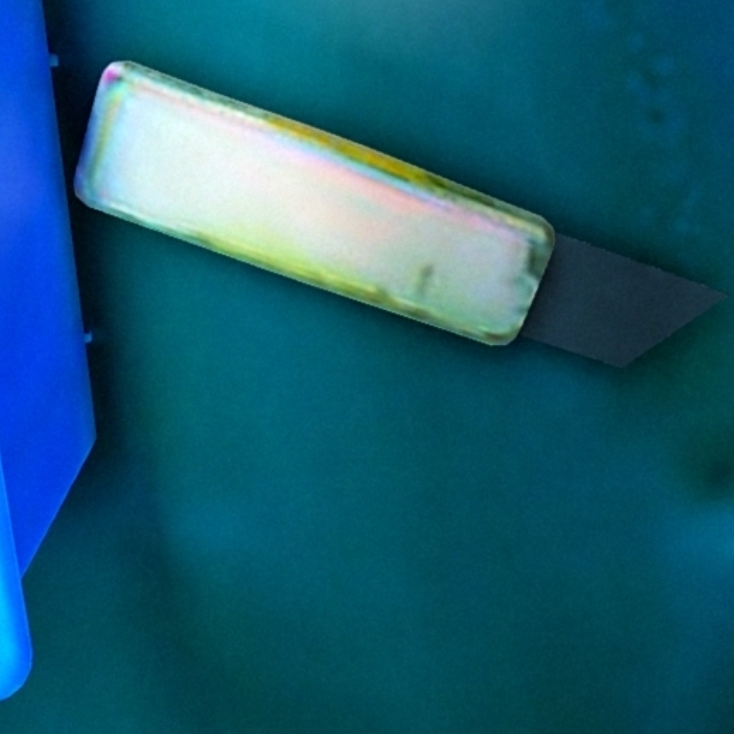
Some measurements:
Question: Distance from camera: which is greater, the spot at pixel (429, 719) or the spot at pixel (361, 222)?
Answer: Farther: the spot at pixel (429, 719)

Question: the depth at the spot at pixel (467, 258)?
Answer: It's roughly 178 mm from the lens.

Question: the spot at pixel (529, 246) vs the spot at pixel (173, 699), which is further away
Answer: It would be the spot at pixel (173, 699).

Question: I want to know how far the spot at pixel (449, 144) is from the camera.
Answer: Looks like 180 mm.

Question: What's the distance to the spot at pixel (617, 552) from the camera position?
Answer: Roughly 206 mm from the viewpoint.

